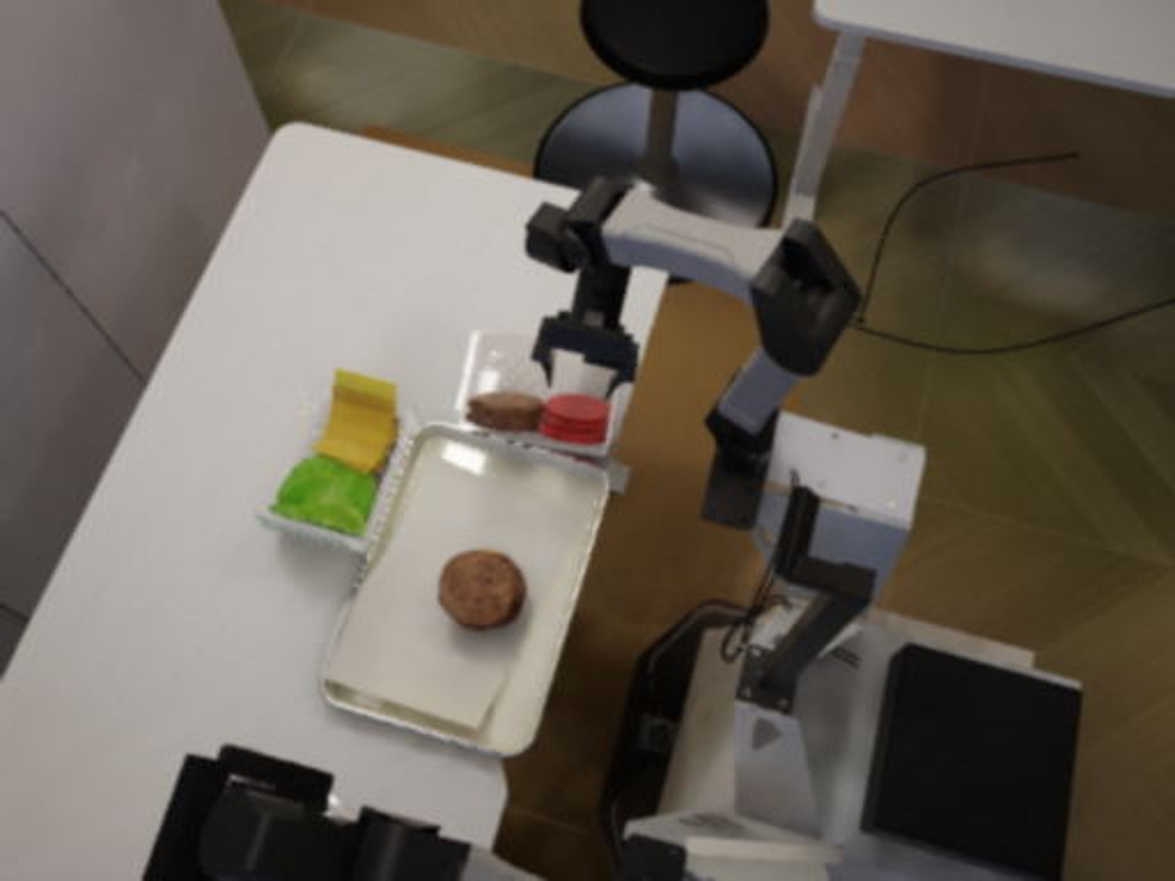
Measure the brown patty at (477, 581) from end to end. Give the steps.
True size: about 8.9 cm
Endpoints: (477, 550), (477, 628)
Size in the image = 628 - 550 = 78 px
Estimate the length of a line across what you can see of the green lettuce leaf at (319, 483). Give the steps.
True size: about 10.6 cm
Endpoints: (284, 478), (369, 490)
Size in the image = sqrt((369 - 284)^2 + (490 - 478)^2) = 86 px
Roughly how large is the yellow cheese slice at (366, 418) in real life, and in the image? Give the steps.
True size: about 7.7 cm
Endpoints: (330, 409), (389, 425)
Size in the image = sqrt((389 - 330)^2 + (425 - 409)^2) = 61 px
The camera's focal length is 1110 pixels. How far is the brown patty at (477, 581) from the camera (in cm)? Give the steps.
Depth = focal length * true size / size in the image = 1110 * 8.9 / 78 = 126.7 cm
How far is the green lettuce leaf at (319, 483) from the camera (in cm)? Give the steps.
Depth = focal length * true size / size in the image = 1110 * 10.6 / 86 = 136.8 cm
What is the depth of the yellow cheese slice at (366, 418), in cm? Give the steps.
Depth = focal length * true size / size in the image = 1110 * 7.7 / 61 = 140.1 cm
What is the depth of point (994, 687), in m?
1.427
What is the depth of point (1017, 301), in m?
2.454
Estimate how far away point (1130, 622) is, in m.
2.178
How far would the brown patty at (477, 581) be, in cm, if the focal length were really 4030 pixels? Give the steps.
Depth = focal length * true size / size in the image = 4030 * 8.9 / 78 = 459.8 cm
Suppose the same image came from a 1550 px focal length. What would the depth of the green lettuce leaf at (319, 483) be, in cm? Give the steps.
Depth = focal length * true size / size in the image = 1550 * 10.6 / 86 = 191.0 cm
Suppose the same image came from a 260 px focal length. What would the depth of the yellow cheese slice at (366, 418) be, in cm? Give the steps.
Depth = focal length * true size / size in the image = 260 * 7.7 / 61 = 32.8 cm
